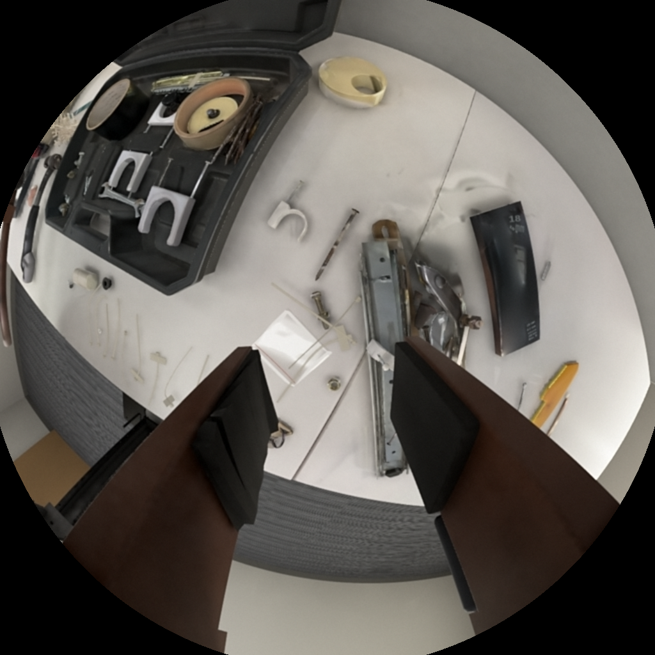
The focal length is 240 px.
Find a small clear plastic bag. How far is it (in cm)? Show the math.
Location: (283, 350)
Edge pixels: (268, 327), (304, 363)
Apparent size = √((304 - 268)² + (363 - 327)²) = 51 px
True size ≈ 5.0 cm
Depth = focal length × true size / apparent size = 240 × 5.0 / 51 = 23.5 cm
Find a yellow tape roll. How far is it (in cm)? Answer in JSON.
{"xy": [338, 83], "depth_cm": 14.4}
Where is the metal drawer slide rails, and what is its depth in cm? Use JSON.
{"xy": [375, 256], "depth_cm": 19.3}
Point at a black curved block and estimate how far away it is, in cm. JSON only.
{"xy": [512, 254], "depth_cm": 19.1}
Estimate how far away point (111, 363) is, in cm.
23.9
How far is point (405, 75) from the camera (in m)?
0.15
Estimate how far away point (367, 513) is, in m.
1.32
